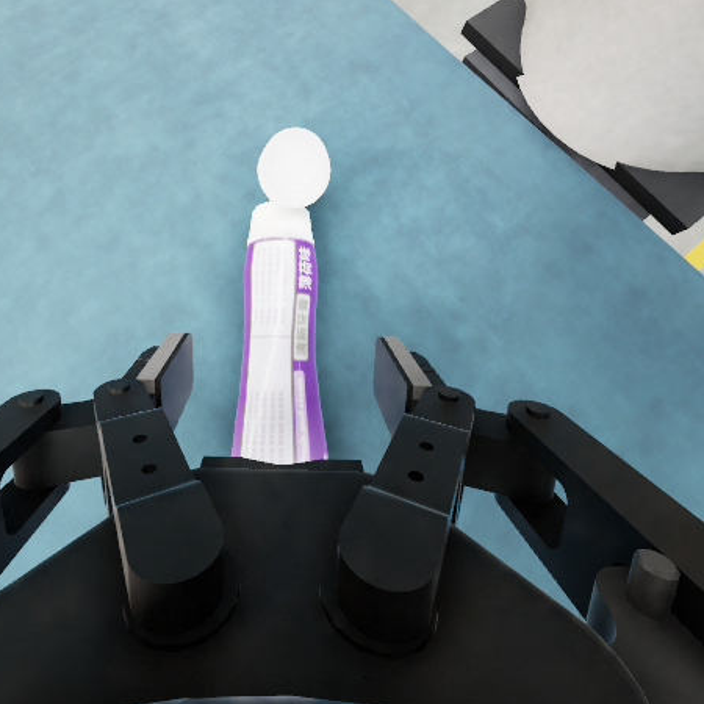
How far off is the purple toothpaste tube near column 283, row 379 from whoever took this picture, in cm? 18.5 centimeters.
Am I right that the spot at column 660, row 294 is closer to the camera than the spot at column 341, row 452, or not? No.
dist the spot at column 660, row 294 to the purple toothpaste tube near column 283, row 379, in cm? 20.3 centimeters.
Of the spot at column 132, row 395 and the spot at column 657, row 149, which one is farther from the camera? The spot at column 657, row 149.
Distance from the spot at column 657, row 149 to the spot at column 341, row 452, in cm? 22.6 centimeters.
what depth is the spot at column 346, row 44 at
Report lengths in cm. 24.0 centimeters.
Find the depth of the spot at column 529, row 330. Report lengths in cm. 24.0 centimeters.
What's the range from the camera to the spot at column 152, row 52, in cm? 21.8 centimeters.
